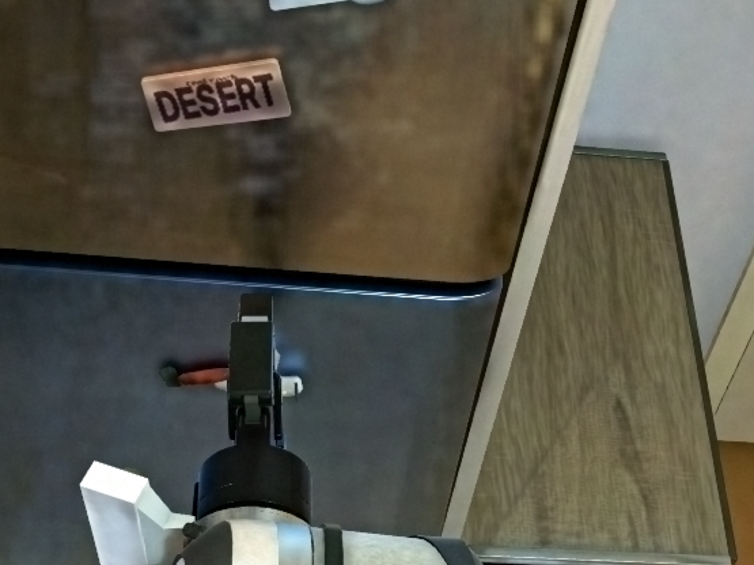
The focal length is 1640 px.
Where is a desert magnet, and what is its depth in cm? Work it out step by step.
Position in the image: (235, 97)
Edge pixels: (148, 106), (285, 86)
Size in the image = √((285 - 148)² + (106 - 86)²) = 138 px
Actual size ≈ 8.6 cm
Distance = focal length · actual size / size in the image = 1640 · 8.6 / 138 = 102.2 cm
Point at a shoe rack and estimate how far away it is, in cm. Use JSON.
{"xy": [588, 446], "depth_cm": 183.1}
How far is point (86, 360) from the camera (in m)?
1.213
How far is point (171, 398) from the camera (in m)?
1.254
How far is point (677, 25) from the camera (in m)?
1.987
